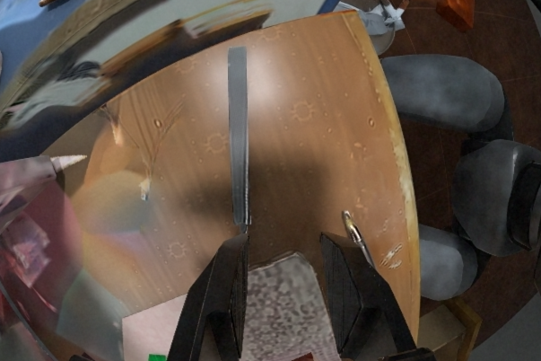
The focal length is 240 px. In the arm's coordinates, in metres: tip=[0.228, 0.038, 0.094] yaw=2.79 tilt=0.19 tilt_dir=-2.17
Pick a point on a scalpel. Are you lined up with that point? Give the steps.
Scalpel: at (241, 194)
Going straight down, the gripper lands at: (281, 208)
Gap right in the image ≈ -0.022 m
Gap up in the image ≈ 0.009 m
Image right, in the arm's axes = (cos(yaw), sin(yaw)) = (cos(2.79), sin(2.79)) = (-0.939, 0.344)
Image up, in the arm's axes = (-sin(yaw), cos(yaw)) = (-0.344, -0.939)
Move = gap right × image right + gap up × image up = -0.022 × (-0.939, 0.344) + 0.009 × (-0.344, -0.939) = (0.018, -0.016) m
New position = tip + move = (0.228, 0.038) + (0.018, -0.016) = (0.246, 0.022) m
Length of the move = √(0.018² + (-0.016)²) = 0.024 m
Lined up (within 0.02 m)? 0.024 ≥ 0.02, so no
